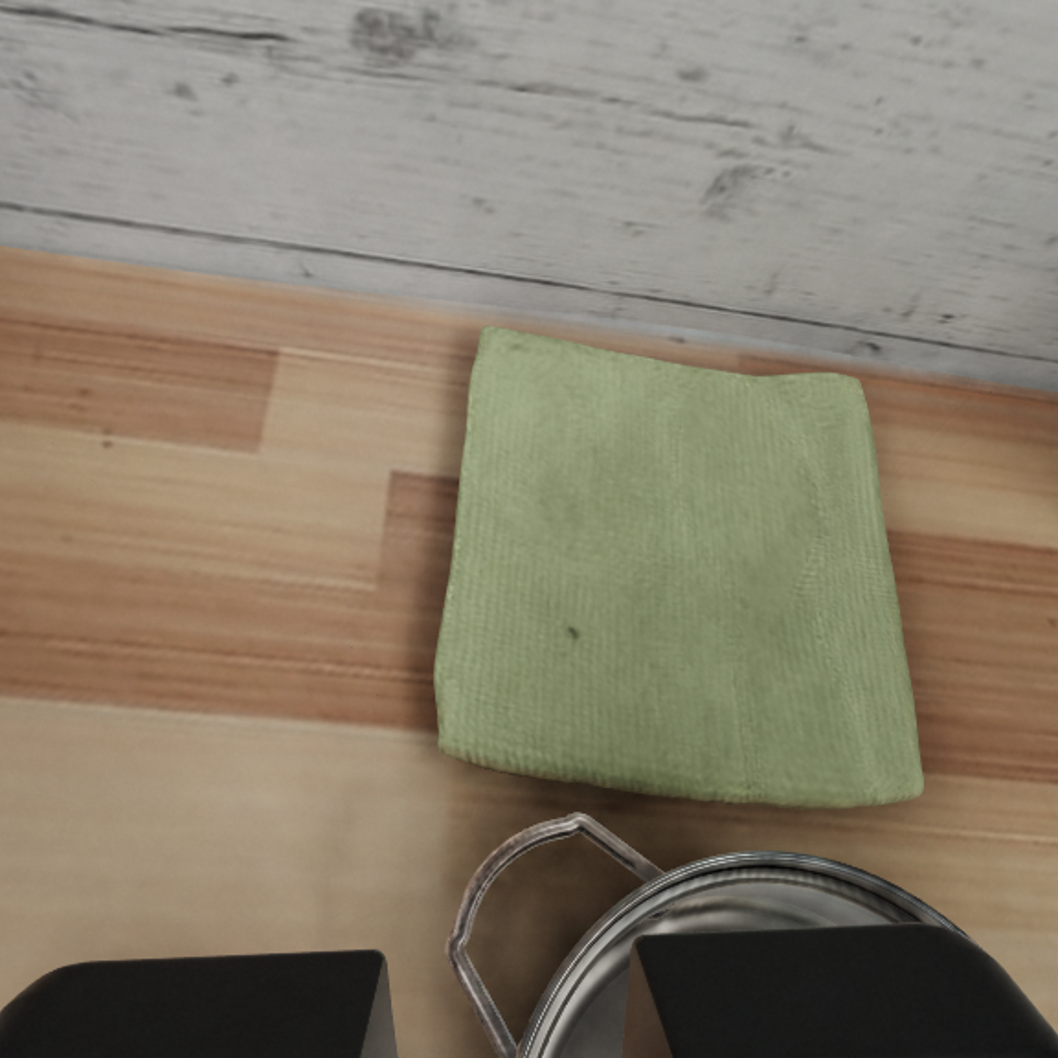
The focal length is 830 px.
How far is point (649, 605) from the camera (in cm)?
18.5
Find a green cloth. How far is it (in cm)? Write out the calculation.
Pixel: (750, 526)
Endpoints: (454, 546), (897, 601)
Span in pixels = sqrt((897 - 454)^2 + (601 - 546)^2) = 446 px
True span: about 10.4 cm
Distance = focal length * true span / span in pixels = 830 * 10.4 / 446 = 19.4 cm
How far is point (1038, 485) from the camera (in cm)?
22.5
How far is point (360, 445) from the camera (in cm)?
19.9
